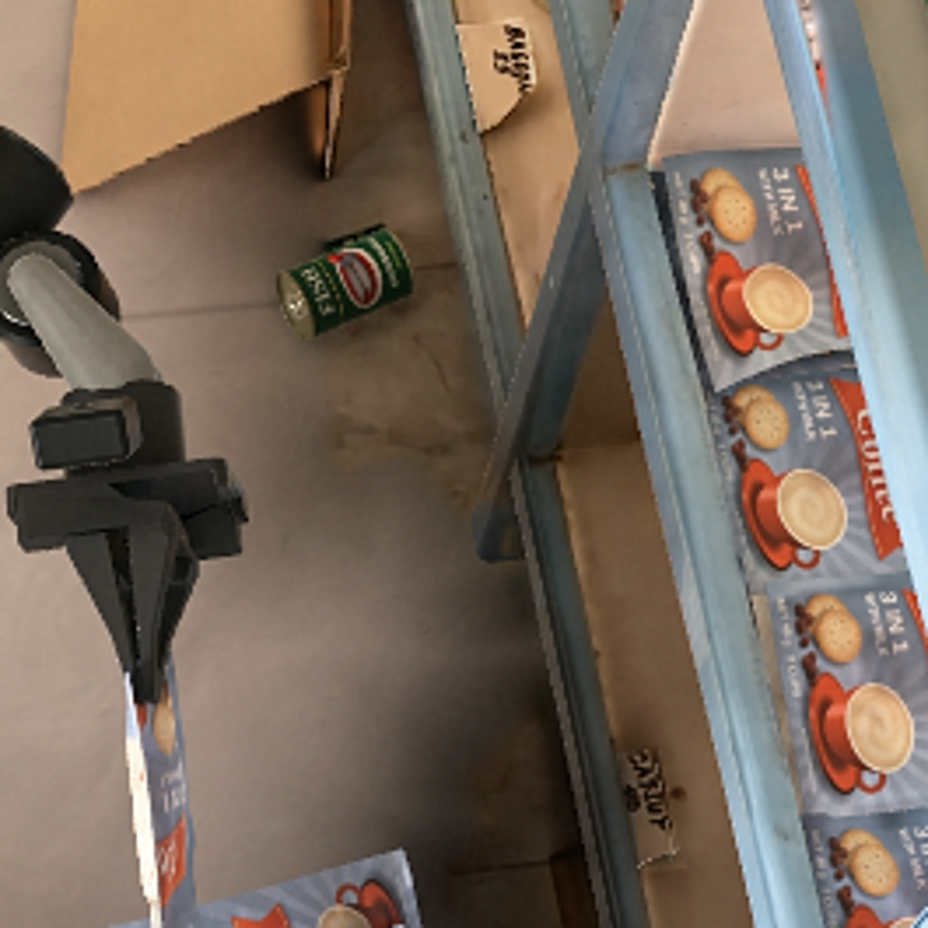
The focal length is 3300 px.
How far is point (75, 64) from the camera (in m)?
2.427
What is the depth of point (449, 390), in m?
2.365
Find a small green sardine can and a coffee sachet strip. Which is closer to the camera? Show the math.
Small green sardine can: at (365, 278), depth ≈ 233.7 cm
Coffee sachet strip: at (148, 775), depth ≈ 150.2 cm
Depths: 150.2 < 233.7
Closer: coffee sachet strip
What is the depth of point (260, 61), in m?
2.330
